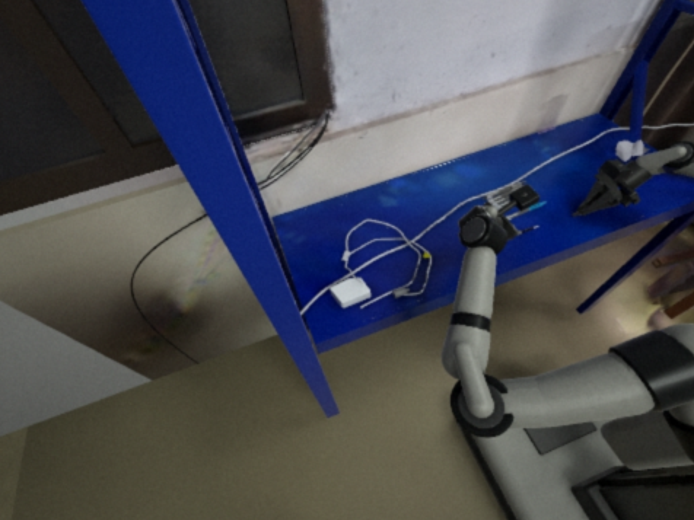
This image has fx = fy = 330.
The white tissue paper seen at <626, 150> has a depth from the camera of 95.0 centimetres.
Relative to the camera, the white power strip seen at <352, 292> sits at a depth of 73.9 centimetres.
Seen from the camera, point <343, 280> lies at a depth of 79.1 centimetres.
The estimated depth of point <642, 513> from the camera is 74.5 centimetres.
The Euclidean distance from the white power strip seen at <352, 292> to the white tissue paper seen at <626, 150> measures 87.7 centimetres.
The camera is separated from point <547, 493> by 93.2 centimetres.
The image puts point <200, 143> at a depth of 29.2 centimetres.
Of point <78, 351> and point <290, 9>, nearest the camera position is point <290, 9>.
